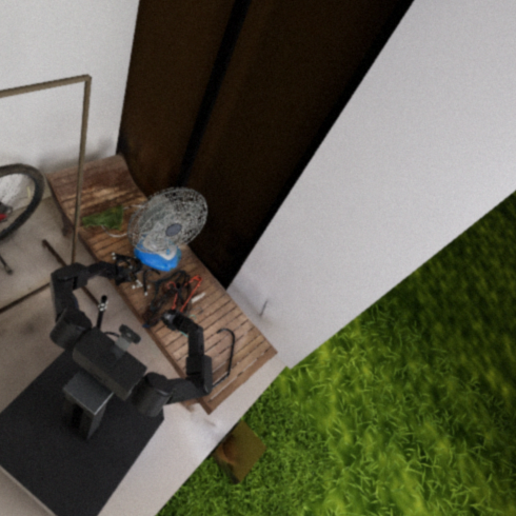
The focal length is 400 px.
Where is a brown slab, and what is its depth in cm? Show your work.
Location: (245, 454)
Edges: (223, 439), (253, 465)
Size in the image = √((253 - 223)² + (465 - 439)²) = 40 px
Physical size ≈ 21.3 cm
Distance from the camera = focal length · physical size / size in the image = 400 · 21.3 / 40 = 213.0 cm
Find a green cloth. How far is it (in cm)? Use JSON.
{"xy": [117, 213], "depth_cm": 251.2}
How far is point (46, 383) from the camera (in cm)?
188.3
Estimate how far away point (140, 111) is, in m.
2.615
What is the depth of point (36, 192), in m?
2.469
